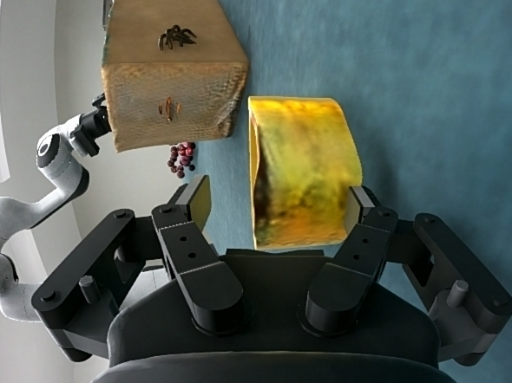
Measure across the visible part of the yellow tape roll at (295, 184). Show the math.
Actual size ≈ 8.0 cm
Edge pixels: (304, 98), (307, 245)
Size in the image = √((307 - 304)² + (245 - 98)²) = 147 px
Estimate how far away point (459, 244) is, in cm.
8.5
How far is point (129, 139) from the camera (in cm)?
32.1
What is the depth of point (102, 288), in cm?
7.4
